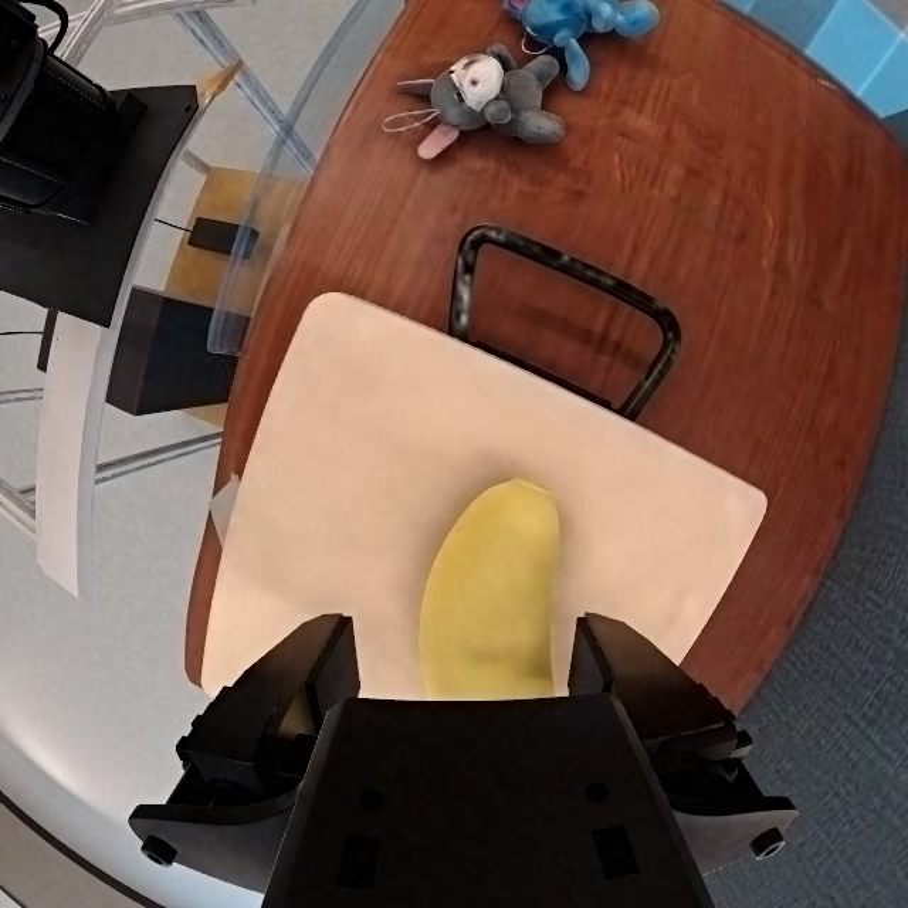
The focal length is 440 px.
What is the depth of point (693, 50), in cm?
17.1
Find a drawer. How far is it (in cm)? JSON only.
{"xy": [461, 278], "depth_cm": 16.1}
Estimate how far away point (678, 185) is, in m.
0.191
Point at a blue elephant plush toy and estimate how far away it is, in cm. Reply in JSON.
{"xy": [559, 27], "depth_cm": 15.3}
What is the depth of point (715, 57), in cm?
17.1
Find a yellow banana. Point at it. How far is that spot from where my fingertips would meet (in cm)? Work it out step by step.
Where the fingertips would meet: at (463, 649), depth ≈ 10.2 cm
Yellow banana: at (505, 613), depth ≈ 9.0 cm
Ahead = object depth - fingertip depth = 9.0 - 10.2 = -1.2 cm
Right of the fingertips ≈ 0.9 cm
Down from the fingertips ≈ -1.4 cm
Distance = sqrt(ahead^2 + right^2 + down^2) = sqrt((-1.2)^2 + 0.9^2 + (-1.4)^2) = 2.1 cm
